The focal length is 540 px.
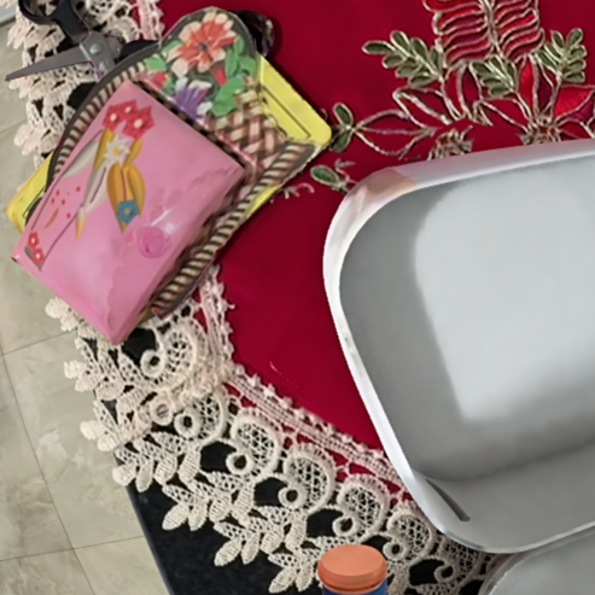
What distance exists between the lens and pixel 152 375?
0.211 metres

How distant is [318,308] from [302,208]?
0.039m

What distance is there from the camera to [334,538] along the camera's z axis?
212 mm

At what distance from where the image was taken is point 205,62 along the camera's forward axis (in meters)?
0.195

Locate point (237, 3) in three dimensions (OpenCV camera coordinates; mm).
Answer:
(-28, -123, 202)

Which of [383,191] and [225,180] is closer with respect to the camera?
[383,191]

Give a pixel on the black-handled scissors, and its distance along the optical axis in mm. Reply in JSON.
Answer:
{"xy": [101, 58], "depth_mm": 202}

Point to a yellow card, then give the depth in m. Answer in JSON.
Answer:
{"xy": [272, 97], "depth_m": 0.198}

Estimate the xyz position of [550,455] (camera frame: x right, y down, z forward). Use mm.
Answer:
(106, 64, 200)

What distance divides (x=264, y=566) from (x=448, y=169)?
179 mm

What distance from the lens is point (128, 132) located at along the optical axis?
0.188 metres

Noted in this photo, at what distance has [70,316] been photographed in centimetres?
21.4

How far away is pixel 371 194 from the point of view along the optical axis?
0.162 meters

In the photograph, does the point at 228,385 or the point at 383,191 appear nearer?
the point at 383,191

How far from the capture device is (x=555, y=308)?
0.197m

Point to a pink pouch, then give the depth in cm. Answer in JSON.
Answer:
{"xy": [124, 190], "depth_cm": 18.9}

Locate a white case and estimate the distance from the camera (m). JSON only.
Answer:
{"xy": [488, 345], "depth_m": 0.200}

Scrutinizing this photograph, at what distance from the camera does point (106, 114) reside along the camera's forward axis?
191 millimetres

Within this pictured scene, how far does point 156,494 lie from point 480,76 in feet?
0.723
